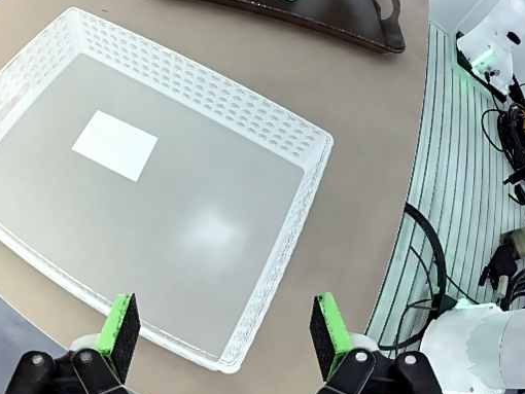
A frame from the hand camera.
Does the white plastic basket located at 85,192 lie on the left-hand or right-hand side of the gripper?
Left.
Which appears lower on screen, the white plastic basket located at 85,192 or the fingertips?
In the picture, the fingertips appear lower than the white plastic basket located at 85,192.
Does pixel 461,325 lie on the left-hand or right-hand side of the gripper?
Right.
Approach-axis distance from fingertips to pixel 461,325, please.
Close to 13.4 cm.
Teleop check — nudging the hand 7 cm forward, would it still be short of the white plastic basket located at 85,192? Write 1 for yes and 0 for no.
0
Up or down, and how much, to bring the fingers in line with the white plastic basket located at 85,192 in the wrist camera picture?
Just 3.4 cm up.
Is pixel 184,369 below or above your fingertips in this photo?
Pixel 184,369 appears below the fingertips in the photo.
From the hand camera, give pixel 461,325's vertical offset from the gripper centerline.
Looks like 21.2 cm down.
